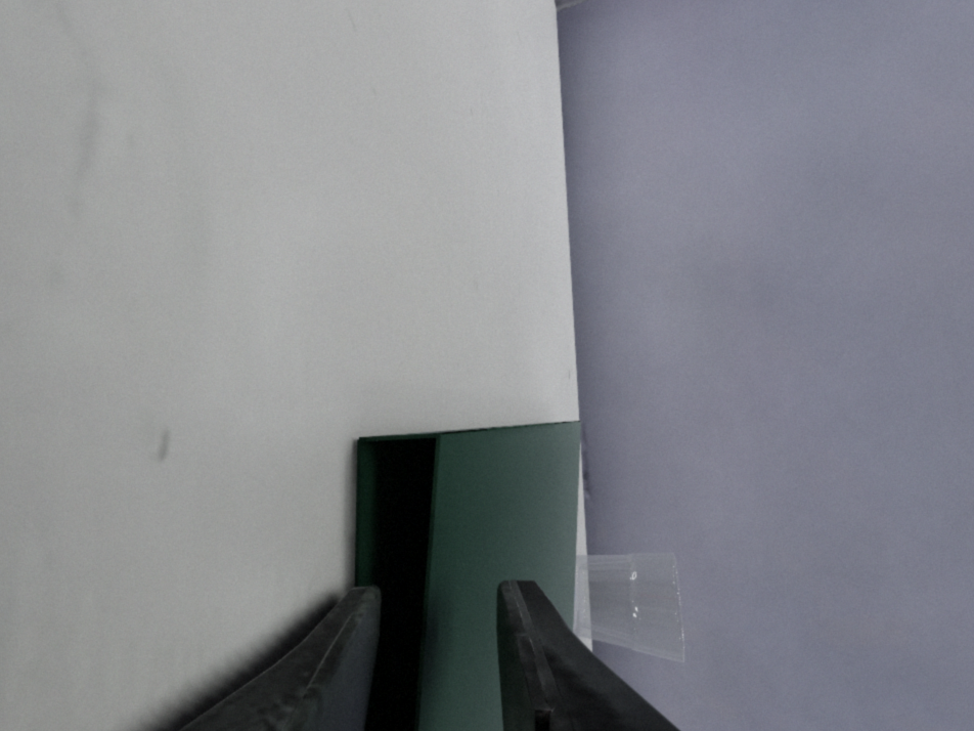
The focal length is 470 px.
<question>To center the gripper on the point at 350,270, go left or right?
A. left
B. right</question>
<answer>A</answer>
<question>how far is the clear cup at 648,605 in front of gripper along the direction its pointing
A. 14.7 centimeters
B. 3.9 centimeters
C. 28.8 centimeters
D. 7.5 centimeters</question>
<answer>C</answer>
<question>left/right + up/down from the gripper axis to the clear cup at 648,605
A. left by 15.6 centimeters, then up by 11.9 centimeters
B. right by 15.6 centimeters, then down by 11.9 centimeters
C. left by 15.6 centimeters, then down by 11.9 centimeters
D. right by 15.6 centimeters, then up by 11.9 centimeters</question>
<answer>B</answer>
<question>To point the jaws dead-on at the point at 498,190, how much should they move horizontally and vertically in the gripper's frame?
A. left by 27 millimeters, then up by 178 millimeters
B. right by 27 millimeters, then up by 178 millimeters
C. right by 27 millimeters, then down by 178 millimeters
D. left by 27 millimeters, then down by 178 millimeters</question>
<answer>B</answer>
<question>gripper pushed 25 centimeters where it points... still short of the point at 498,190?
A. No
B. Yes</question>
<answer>A</answer>
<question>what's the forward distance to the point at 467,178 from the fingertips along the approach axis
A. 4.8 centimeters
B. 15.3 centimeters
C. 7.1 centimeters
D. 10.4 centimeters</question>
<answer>D</answer>
